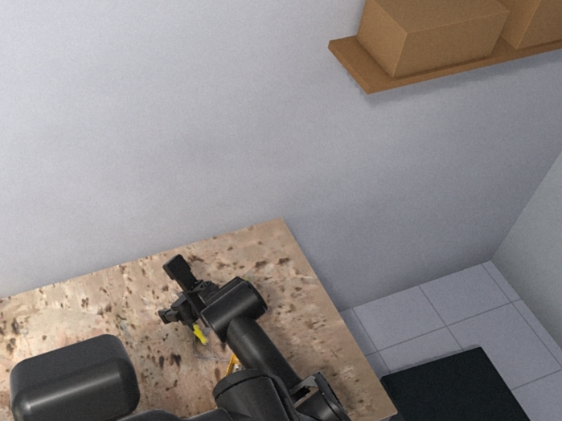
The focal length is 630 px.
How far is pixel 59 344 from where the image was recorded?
1515mm

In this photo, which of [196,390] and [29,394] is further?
[196,390]

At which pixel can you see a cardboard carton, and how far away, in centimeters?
[395, 39], 129.7 centimeters

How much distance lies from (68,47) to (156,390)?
2.684 ft

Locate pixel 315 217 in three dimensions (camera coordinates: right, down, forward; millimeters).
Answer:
(101, 20, 1939)

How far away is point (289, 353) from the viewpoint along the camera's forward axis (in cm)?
157.9

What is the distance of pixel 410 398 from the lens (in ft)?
6.87

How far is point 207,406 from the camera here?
4.810ft

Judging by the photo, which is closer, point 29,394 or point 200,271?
point 29,394

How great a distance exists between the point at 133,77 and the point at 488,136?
1.21 metres

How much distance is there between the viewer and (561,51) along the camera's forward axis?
184.5cm

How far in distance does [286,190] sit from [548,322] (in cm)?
139.2

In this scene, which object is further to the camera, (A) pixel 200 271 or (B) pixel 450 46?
(A) pixel 200 271

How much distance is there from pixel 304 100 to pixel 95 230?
1.991 ft

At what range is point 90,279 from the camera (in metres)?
1.64

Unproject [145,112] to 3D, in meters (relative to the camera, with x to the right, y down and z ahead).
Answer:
(-0.291, -0.210, 1.316)

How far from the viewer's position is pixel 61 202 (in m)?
1.40

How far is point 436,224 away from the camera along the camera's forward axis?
2328 millimetres
